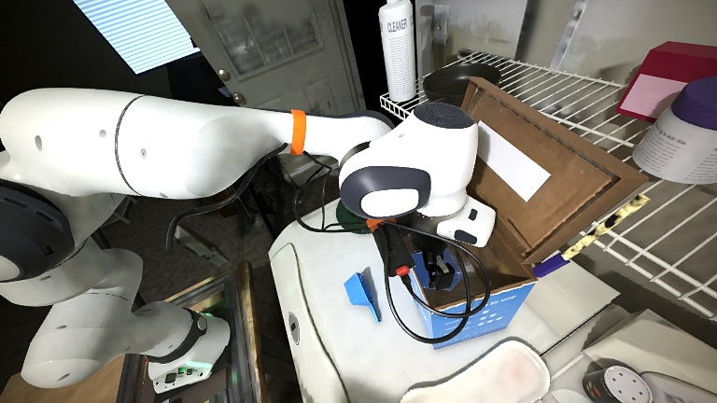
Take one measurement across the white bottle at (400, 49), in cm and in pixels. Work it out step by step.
Physical size: about 7.4 cm
Edges: (383, 51), (414, 49)
Size in the image = sqrt((414 - 383)^2 + (51 - 49)^2) = 31 px
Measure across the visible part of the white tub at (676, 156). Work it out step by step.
Physical size: about 7.7 cm
Edges: (668, 180), (696, 126)
Size in the image = sqrt((696 - 668)^2 + (180 - 126)^2) = 61 px
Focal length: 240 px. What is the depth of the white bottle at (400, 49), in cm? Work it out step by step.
Distance from the camera = focal length * physical size / size in the image = 240 * 7.4 / 31 = 57.3 cm
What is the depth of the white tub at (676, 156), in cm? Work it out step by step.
Distance from the camera = focal length * physical size / size in the image = 240 * 7.7 / 61 = 30.3 cm
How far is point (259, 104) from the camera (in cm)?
179.7
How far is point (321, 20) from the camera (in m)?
1.657
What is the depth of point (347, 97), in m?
2.071
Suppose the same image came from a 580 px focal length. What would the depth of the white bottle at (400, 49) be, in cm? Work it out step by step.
Distance from the camera = focal length * physical size / size in the image = 580 * 7.4 / 31 = 138.5 cm
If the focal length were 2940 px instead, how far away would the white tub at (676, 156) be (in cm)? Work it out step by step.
Distance from the camera = focal length * physical size / size in the image = 2940 * 7.7 / 61 = 371.1 cm
